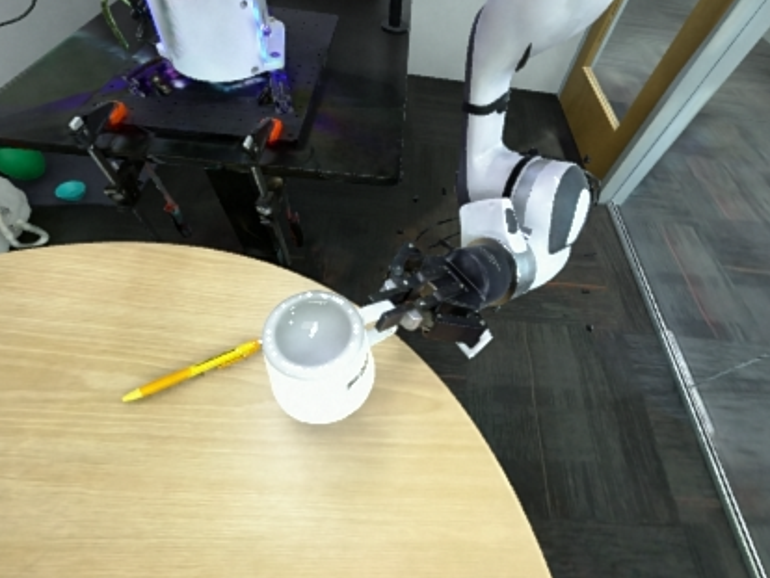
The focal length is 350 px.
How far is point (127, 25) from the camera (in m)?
0.653
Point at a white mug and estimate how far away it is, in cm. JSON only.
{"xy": [330, 331], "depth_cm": 26.5}
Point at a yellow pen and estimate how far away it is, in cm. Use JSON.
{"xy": [229, 355], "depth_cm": 36.5}
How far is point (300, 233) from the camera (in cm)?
67.8
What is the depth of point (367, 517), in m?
0.310
